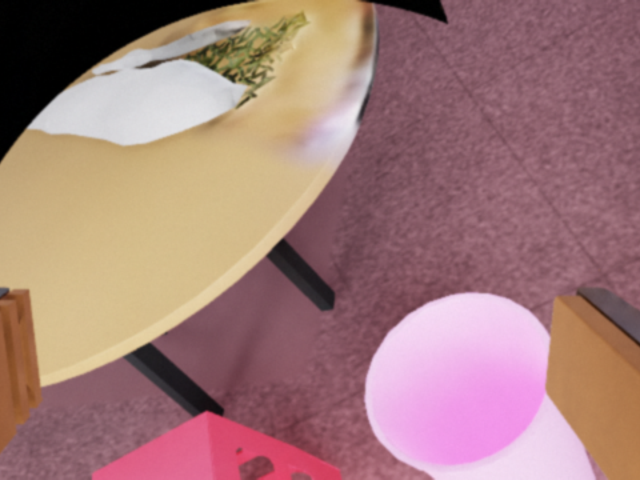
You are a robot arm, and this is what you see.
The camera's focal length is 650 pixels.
The scene depth at the spot at column 8, row 434 is eight centimetres.
From where the picture was taken, the spot at column 568, row 370 is about eight centimetres away.
The scene depth at the spot at column 596, row 402 is seven centimetres.
The spot at column 190, row 386 is more remote from the camera than the spot at column 26, row 306 by one hundred sixty-five centimetres.
Measured point to point, the spot at column 568, row 370 and the spot at column 190, row 386 are one hundred seventy-three centimetres apart.
The distance from the camera to the spot at column 594, row 300 is eight centimetres.
